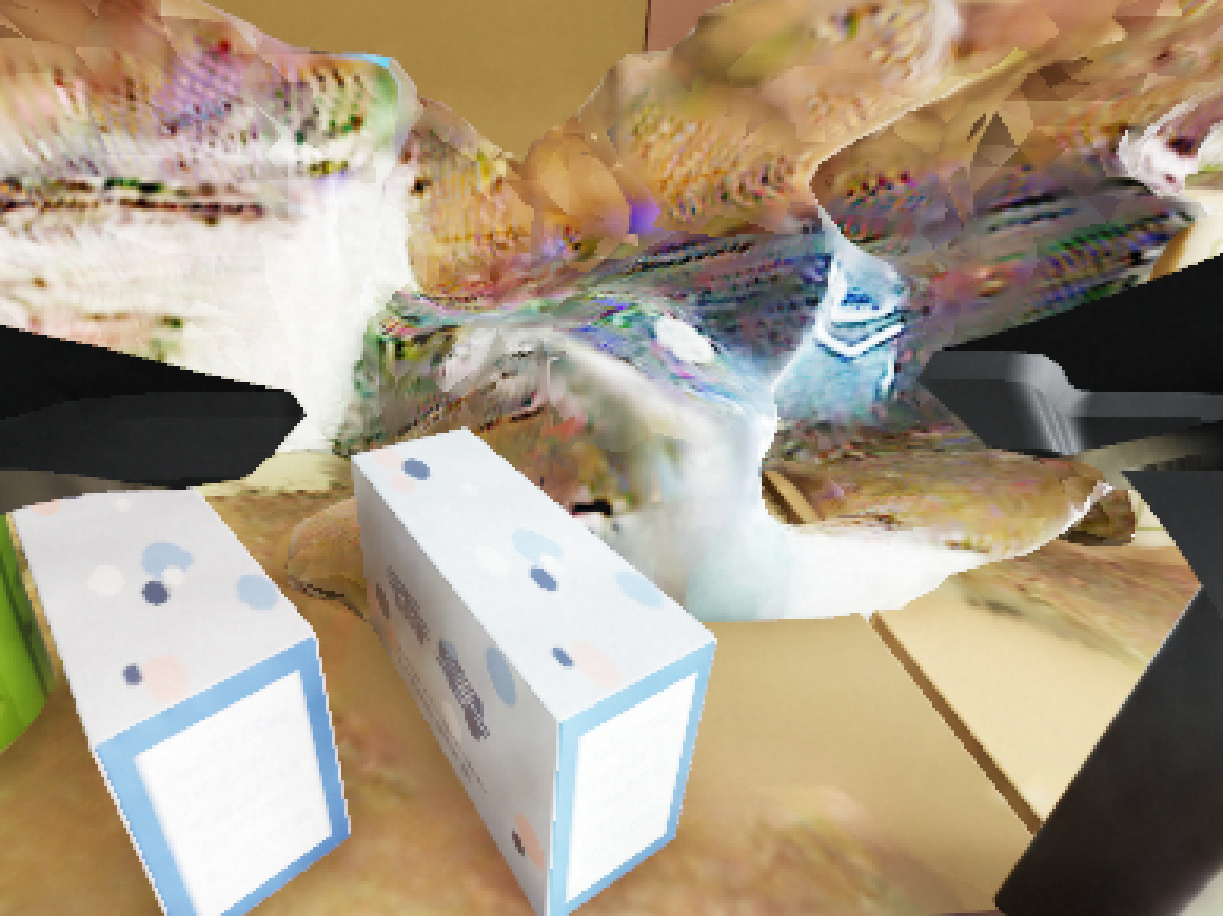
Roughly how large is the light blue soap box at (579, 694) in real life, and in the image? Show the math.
Real size ≈ 11.1 cm
Opposite edges: (431, 436), (664, 843)
Size in the image = √((664 - 431)² + (843 - 436)²) = 469 px
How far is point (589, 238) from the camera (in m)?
0.301
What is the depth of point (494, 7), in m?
0.380
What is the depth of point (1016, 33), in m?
0.206
